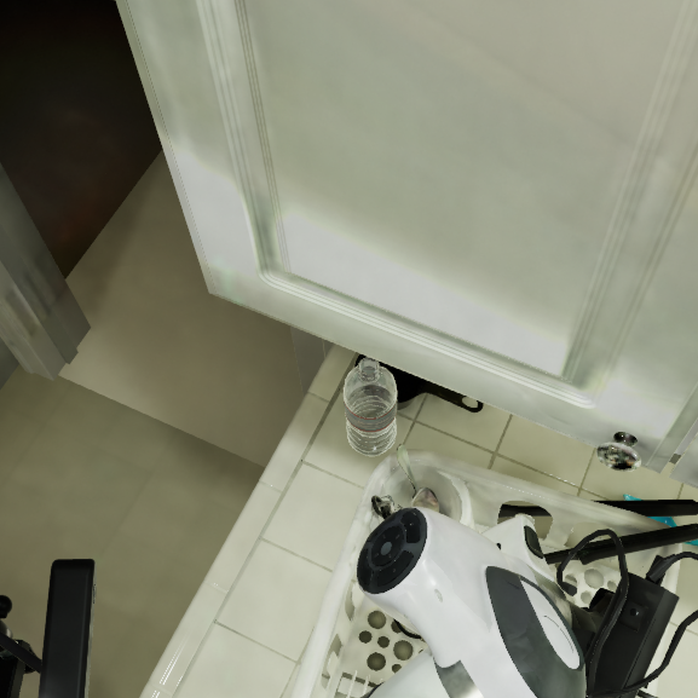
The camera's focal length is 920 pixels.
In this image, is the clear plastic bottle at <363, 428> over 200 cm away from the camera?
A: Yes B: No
B
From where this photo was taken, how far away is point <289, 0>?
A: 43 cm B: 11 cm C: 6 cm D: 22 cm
A
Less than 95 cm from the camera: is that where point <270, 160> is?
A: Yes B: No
A
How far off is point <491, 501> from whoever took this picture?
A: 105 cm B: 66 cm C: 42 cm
A
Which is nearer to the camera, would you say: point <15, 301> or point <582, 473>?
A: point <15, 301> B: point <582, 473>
B
